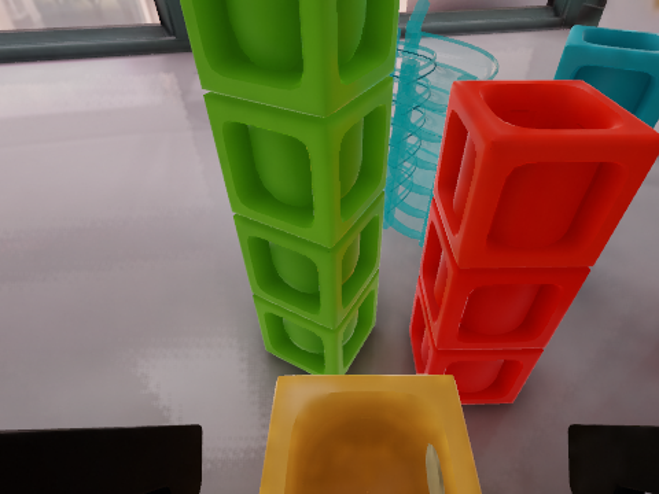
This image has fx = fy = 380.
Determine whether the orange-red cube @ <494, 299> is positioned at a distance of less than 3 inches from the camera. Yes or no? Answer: no
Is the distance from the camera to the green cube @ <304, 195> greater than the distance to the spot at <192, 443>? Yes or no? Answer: yes
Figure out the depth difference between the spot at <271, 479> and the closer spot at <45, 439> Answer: ~1.3 inches
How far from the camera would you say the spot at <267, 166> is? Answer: ~4.9 inches
